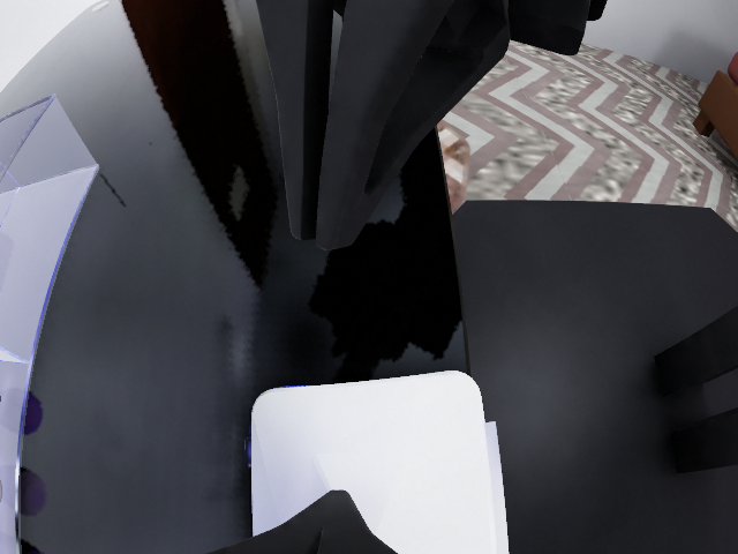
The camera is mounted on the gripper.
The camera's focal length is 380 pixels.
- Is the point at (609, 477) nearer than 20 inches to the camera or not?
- yes
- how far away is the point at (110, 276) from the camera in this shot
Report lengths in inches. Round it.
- ~5 inches
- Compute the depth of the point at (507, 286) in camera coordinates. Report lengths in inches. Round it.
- ~16 inches
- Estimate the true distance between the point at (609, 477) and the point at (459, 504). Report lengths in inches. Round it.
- ~13 inches
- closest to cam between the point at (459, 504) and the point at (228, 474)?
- the point at (459, 504)
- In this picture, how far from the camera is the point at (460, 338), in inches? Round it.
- ~5 inches
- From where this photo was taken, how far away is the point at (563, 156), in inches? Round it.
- ~33 inches
